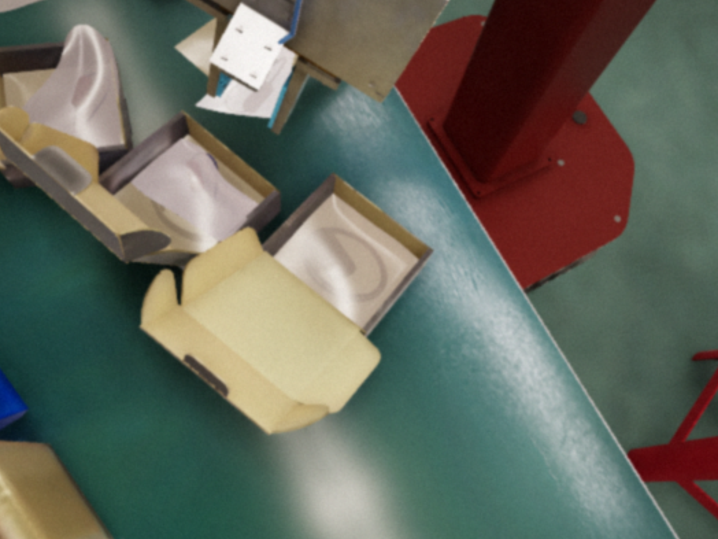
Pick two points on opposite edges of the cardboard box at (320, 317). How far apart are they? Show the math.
Actual size ≈ 13.6 cm
Edge pixels: (226, 238), (377, 364)
Apparent size = √((377 − 226)² + (364 − 238)²) = 197 px
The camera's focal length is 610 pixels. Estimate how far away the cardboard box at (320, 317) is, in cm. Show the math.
Depth = focal length × actual size / apparent size = 610 × 13.6 / 197 = 42.1 cm
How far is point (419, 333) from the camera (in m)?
0.499
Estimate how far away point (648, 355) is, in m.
1.373
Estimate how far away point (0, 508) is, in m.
0.326
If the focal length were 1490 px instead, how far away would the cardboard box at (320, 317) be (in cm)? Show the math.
Depth = focal length × actual size / apparent size = 1490 × 13.6 / 197 = 102.9 cm
